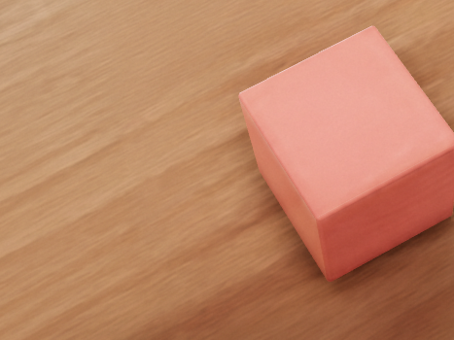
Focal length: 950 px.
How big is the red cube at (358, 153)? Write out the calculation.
Physical size ≈ 4.0 cm
Edges: (306, 59), (406, 240)
Size in pixels = sqrt((406 - 306)^2 + (240 - 59)^2) = 207 px
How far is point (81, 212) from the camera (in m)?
0.20
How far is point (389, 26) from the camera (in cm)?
21.2
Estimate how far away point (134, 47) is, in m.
0.21
